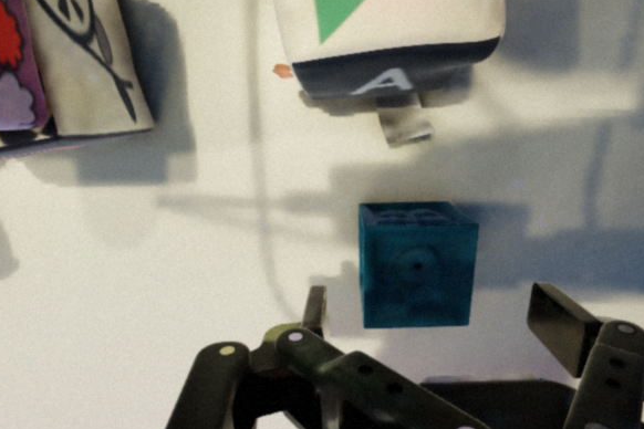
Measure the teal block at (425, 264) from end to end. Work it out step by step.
True size ~ 5.5 cm
Edges: (359, 264), (474, 264)
Apparent size = 474 - 359 = 115 px
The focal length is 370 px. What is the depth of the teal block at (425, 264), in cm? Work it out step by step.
Depth = focal length * true size / apparent size = 370 * 5.5 / 115 = 17.7 cm
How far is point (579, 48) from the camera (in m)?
0.20
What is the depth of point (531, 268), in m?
0.24
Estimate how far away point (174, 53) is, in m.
0.19
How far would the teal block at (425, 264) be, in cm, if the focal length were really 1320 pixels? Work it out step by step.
Depth = focal length * true size / apparent size = 1320 * 5.5 / 115 = 63.1 cm
